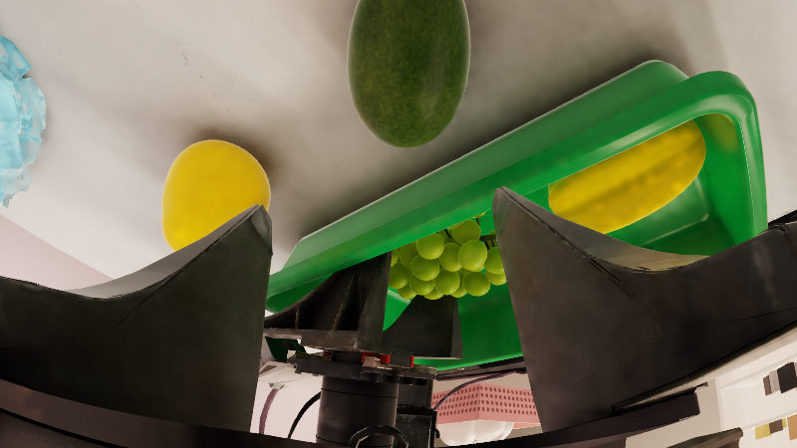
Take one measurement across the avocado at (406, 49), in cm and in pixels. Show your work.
Actual size ≈ 5.2 cm
Edges: (347, 49), (469, 49)
Size in the image = 469 - 347 = 122 px
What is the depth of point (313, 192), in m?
0.327
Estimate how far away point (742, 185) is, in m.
0.179
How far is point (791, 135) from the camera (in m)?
0.213
